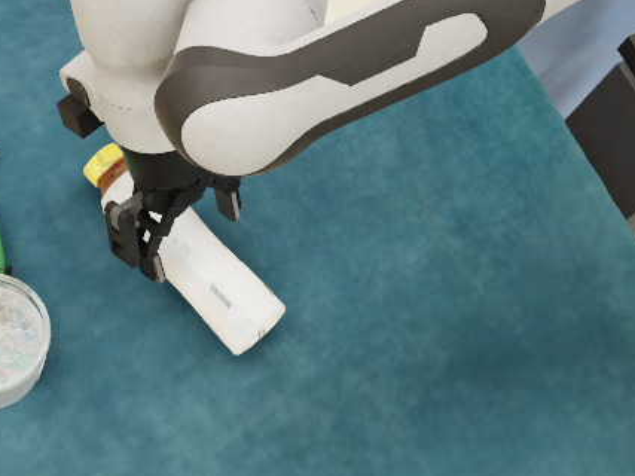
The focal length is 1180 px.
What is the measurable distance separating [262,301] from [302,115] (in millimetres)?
321

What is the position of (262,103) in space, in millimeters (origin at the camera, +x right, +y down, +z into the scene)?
(-35, -84, 745)

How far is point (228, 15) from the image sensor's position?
0.776 metres

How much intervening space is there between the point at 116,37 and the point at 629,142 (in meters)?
0.718

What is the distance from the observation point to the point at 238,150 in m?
0.765

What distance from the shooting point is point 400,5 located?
0.710 m

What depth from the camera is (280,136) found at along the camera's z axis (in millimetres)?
762

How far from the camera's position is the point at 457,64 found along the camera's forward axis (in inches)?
28.71

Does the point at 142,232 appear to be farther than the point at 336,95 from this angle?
Yes

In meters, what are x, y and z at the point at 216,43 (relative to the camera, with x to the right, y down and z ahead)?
(-0.065, -0.123, 0.760)

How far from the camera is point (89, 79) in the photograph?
914mm

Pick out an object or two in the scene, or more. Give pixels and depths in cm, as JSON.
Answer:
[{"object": "white bottle", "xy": [252, 302], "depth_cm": 103.7}]

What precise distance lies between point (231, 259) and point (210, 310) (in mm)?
49

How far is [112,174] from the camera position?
106.4 centimetres

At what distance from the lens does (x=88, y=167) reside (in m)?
1.071

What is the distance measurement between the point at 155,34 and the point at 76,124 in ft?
0.516

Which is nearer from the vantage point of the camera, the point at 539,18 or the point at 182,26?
the point at 539,18

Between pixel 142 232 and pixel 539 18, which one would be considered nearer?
pixel 539 18
